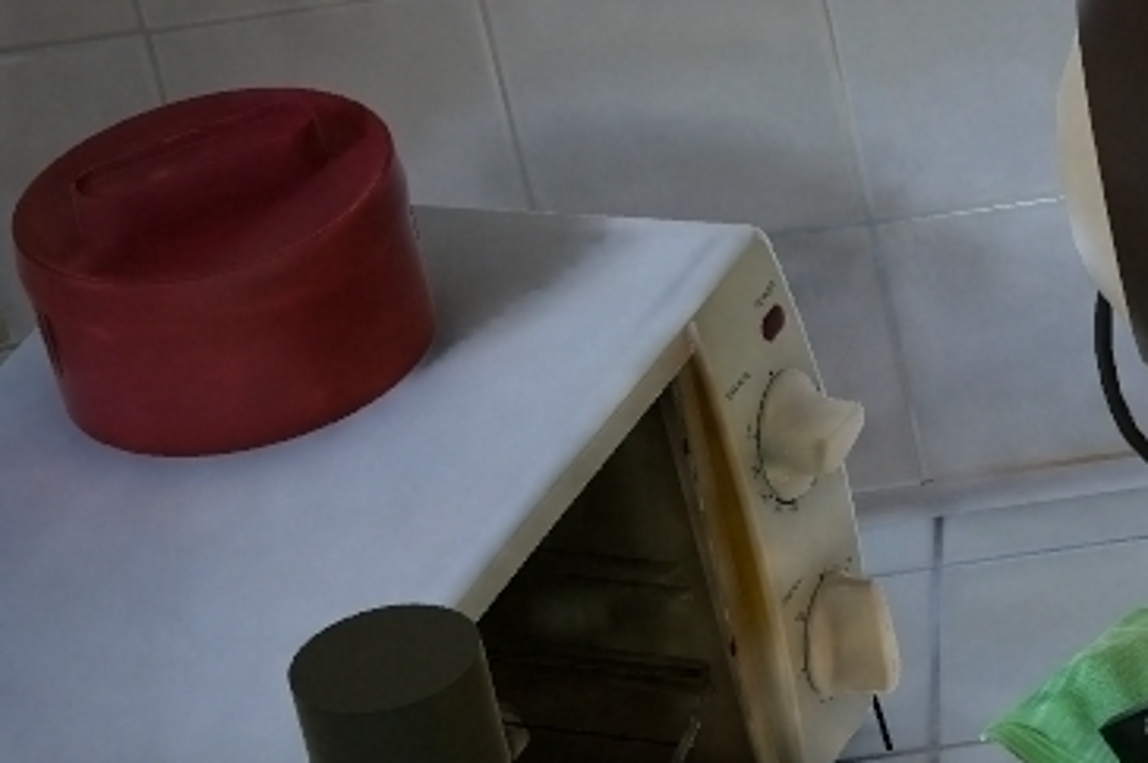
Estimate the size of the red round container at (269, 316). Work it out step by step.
Physical size ≈ 11.8 cm
Edges: (41, 334), (412, 210)
Apparent size = √((412 − 41)² + (334 − 210)²) = 391 px
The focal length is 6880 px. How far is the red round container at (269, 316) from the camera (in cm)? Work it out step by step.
Distance from the camera = focal length × physical size ÷ apparent size = 6880 × 11.8 ÷ 391 = 207.6 cm
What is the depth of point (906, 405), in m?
2.343
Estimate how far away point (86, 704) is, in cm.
195.6
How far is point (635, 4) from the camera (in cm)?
226.1
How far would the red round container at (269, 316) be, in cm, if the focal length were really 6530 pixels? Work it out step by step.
Distance from the camera = focal length × physical size ÷ apparent size = 6530 × 11.8 ÷ 391 = 197.1 cm
